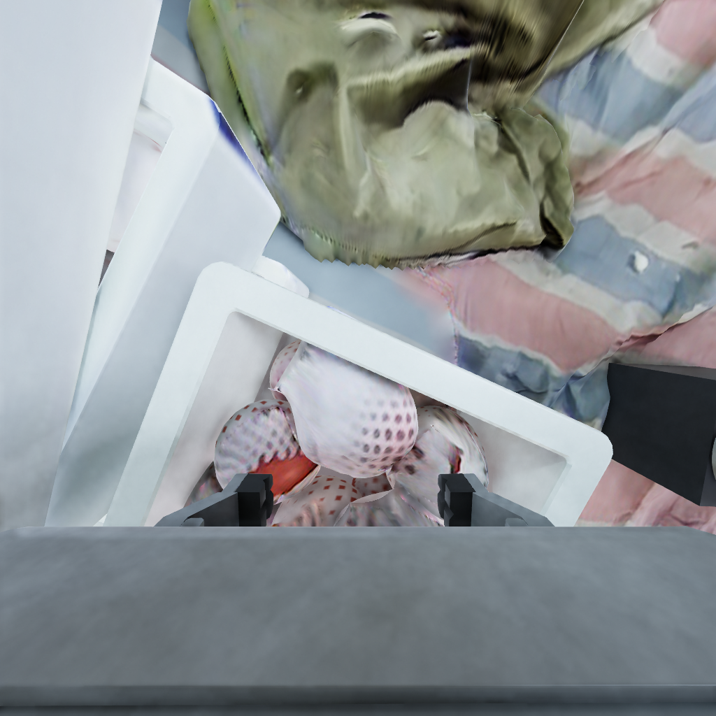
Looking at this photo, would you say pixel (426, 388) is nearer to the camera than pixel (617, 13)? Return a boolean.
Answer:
True
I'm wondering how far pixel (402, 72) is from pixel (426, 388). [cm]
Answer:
33.4
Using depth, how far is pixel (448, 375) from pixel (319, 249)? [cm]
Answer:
32.8
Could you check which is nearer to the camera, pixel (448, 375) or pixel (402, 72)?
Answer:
pixel (448, 375)
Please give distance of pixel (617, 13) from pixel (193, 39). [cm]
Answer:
53.1
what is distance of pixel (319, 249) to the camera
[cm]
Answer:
41.8
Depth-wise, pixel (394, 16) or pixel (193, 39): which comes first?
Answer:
pixel (394, 16)
